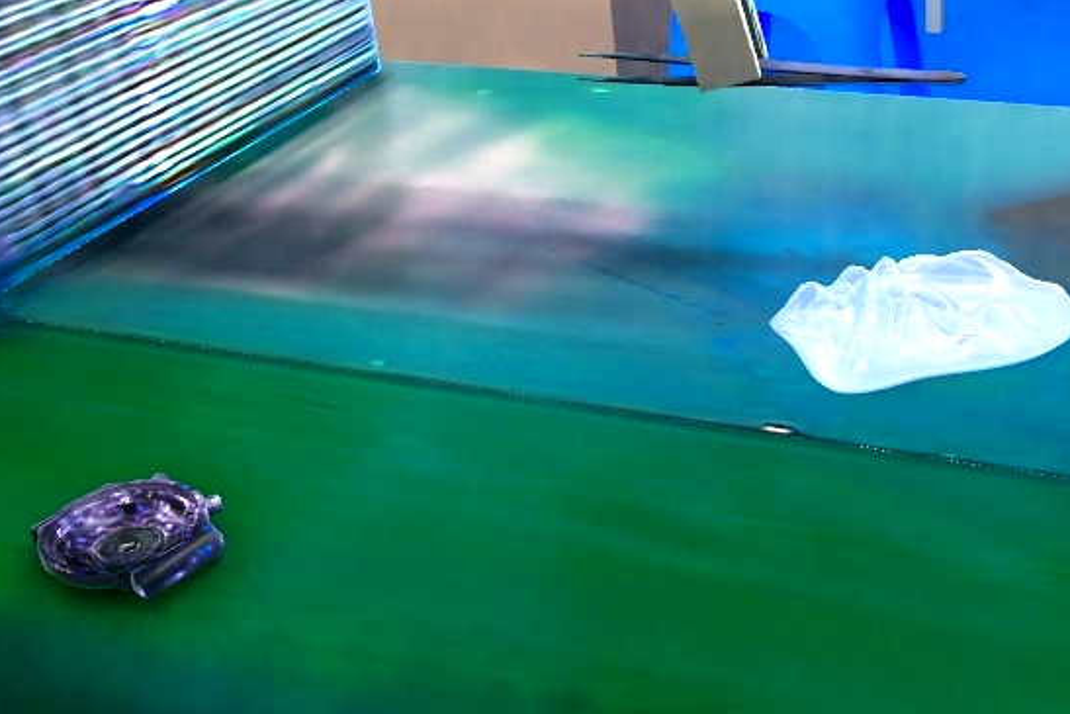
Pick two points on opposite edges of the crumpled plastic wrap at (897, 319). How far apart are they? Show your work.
Actual size ≈ 8.9 cm
Opposite edges: (786, 341), (1061, 289)
Size in the image = √((1061 − 786)² + (341 − 289)²) = 280 px
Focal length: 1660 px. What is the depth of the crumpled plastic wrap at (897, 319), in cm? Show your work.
Distance = focal length × actual size / size in the image = 1660 × 8.9 / 280 = 52.8 cm
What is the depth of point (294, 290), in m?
0.594
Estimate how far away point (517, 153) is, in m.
0.699
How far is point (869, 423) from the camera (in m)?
0.486
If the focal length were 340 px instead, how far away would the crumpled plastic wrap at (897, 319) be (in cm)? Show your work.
Distance = focal length × actual size / size in the image = 340 × 8.9 / 280 = 10.8 cm
